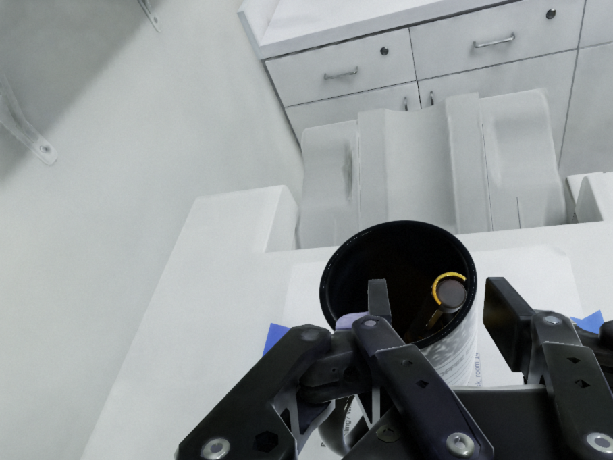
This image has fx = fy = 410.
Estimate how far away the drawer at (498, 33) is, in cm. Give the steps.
Physical size ≈ 15.9 cm
Opposite edges: (493, 7), (505, 62)
Apparent size = sqrt((505 - 493)^2 + (62 - 7)^2) = 56 px
Distance = focal length * physical size / apparent size = 410 * 15.9 / 56 = 116.4 cm
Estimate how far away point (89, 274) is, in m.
0.634
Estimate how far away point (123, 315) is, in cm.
69.1
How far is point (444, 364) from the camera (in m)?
0.223
